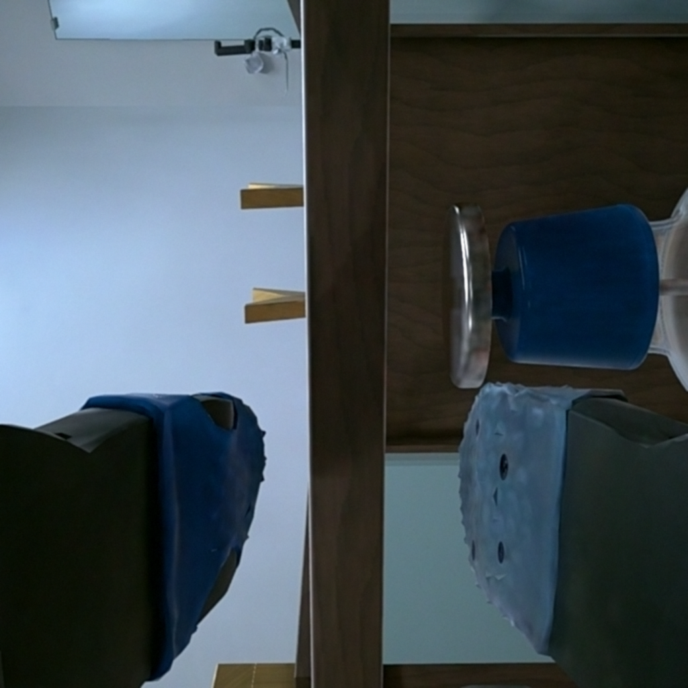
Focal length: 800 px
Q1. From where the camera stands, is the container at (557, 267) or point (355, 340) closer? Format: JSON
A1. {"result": "point (355, 340)"}

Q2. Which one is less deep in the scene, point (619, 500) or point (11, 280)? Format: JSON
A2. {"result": "point (619, 500)"}

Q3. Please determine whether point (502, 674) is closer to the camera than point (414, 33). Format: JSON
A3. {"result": true}

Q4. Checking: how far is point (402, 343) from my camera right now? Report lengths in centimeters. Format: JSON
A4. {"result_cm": 27.4}

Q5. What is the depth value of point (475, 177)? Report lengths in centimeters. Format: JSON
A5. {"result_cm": 25.9}

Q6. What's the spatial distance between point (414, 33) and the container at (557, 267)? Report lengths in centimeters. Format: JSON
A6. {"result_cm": 9.7}

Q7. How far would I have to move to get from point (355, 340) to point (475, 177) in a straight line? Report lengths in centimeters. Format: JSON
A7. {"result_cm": 16.3}

